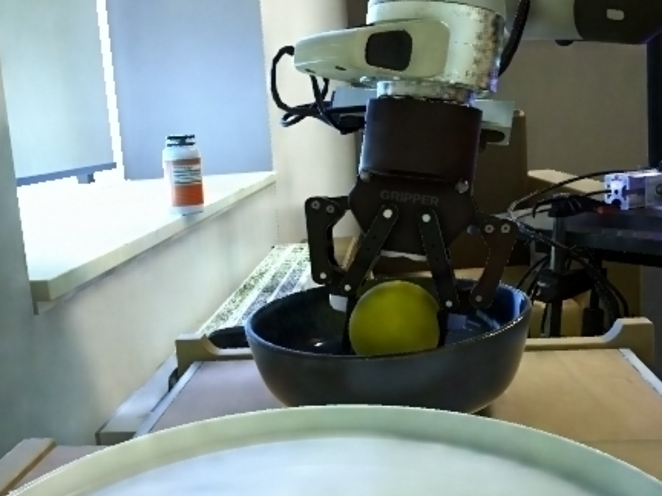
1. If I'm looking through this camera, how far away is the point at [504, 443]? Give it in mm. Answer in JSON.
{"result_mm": 334}
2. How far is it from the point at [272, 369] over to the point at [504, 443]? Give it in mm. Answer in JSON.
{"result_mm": 168}
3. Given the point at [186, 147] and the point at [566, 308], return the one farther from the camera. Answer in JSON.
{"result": "point at [566, 308]"}
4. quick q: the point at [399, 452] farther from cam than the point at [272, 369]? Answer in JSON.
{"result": false}
